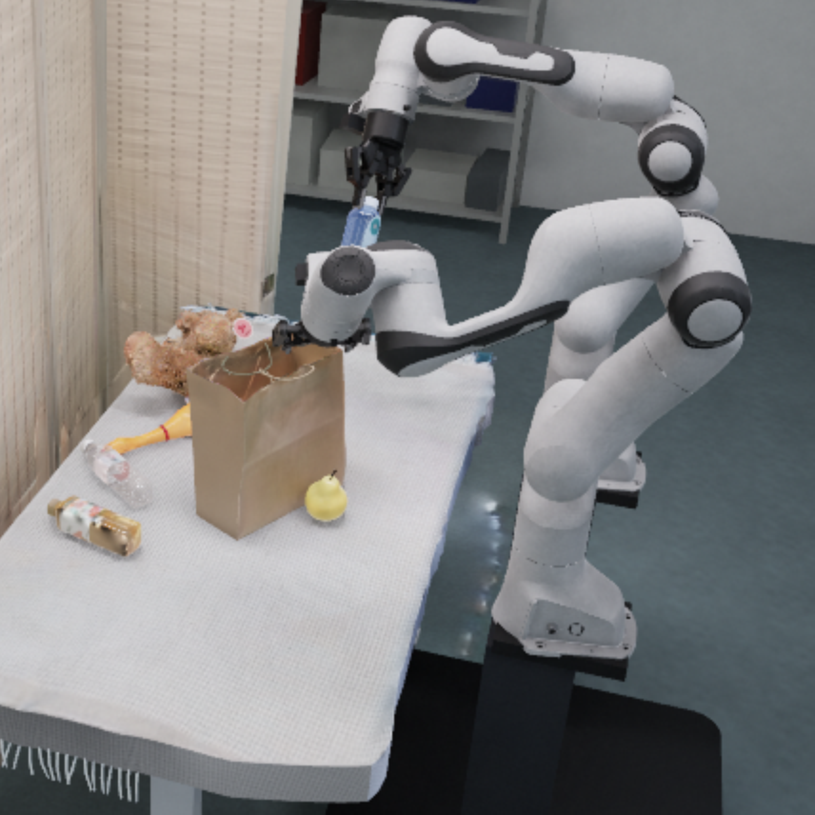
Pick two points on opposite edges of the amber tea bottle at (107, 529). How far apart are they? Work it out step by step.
Physical size ≈ 16.3 cm
Opposite edges: (55, 507), (140, 543)
Apparent size = sqrt((140 - 55)^2 + (543 - 507)^2) = 92 px
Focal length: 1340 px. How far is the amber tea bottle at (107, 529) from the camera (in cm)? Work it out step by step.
Distance = focal length * physical size / apparent size = 1340 * 16.3 / 92 = 237.4 cm
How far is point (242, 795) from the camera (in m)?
1.900
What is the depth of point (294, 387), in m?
2.327
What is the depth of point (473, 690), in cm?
286.1
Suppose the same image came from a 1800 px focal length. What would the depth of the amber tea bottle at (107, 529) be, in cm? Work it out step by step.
Distance = focal length * physical size / apparent size = 1800 * 16.3 / 92 = 318.9 cm
